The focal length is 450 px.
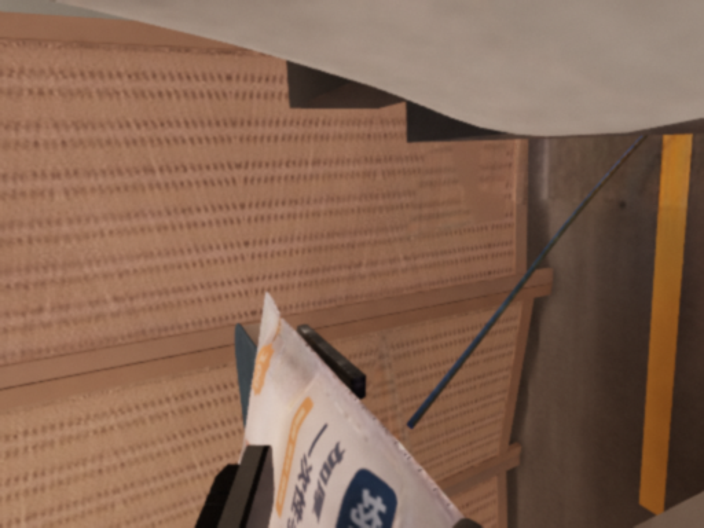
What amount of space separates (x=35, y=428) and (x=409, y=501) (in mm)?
737

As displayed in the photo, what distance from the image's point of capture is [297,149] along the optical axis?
0.750 meters

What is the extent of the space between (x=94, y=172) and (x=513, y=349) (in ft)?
2.989

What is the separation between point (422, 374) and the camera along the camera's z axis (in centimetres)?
95.4

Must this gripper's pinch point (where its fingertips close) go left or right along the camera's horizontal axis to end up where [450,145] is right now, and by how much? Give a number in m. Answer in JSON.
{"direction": "right", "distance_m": 0.187}

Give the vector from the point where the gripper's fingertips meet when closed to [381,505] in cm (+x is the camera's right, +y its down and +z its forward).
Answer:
(0.8, 1.8, 1.8)

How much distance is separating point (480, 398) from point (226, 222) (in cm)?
71.5

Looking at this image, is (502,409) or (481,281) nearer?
(481,281)

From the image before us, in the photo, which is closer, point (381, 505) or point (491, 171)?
point (381, 505)

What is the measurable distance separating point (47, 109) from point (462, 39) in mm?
741

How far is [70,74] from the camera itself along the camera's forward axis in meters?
0.612

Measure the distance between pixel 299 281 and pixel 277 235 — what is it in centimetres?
8.9

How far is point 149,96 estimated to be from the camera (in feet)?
2.142

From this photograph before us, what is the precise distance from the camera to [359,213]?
0.812 metres

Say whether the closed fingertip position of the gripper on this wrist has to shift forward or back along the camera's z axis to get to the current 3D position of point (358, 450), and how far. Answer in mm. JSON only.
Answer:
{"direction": "forward", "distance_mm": 33}

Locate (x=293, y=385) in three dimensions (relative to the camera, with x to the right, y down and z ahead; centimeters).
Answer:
(-3.0, 6.2, 23.1)

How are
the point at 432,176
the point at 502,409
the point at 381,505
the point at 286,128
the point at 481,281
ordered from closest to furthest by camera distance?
the point at 381,505 → the point at 286,128 → the point at 432,176 → the point at 481,281 → the point at 502,409

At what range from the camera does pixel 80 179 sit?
63.5 cm

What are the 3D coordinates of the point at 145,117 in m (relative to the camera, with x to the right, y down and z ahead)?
(-0.301, -0.213, 0.655)

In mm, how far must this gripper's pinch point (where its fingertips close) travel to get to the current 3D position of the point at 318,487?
50

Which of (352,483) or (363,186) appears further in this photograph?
(363,186)

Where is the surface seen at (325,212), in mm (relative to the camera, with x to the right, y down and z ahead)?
(-47, -90, 786)

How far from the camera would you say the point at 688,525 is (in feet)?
1.814

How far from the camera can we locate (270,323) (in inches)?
12.50

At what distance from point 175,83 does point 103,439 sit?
56.2 centimetres

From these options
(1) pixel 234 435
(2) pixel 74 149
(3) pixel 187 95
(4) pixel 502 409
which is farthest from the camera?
(4) pixel 502 409

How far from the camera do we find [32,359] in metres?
0.645
